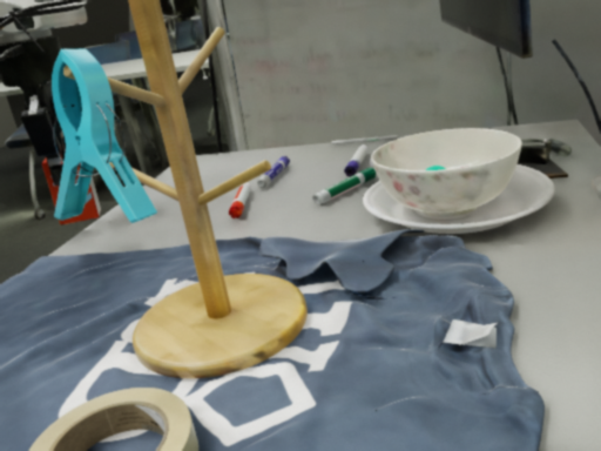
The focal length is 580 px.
Okay, the wooden stand at pixel (x=221, y=340) versus the green marker at pixel (x=337, y=189): which one's closer to the camera?
A: the wooden stand B: the green marker
Answer: A
Estimate, in the real 3D scene, the distance from the light blue clothespin at pixel (x=89, y=121) to the green marker at pixel (x=337, y=189).
A: 48 cm B: 70 cm C: 149 cm D: 103 cm
Answer: A
How far is the light blue clothespin at pixel (x=89, y=121) from where the picture was taken?
A: 39 cm B: 63 cm C: 15 cm D: 24 cm
Answer: A
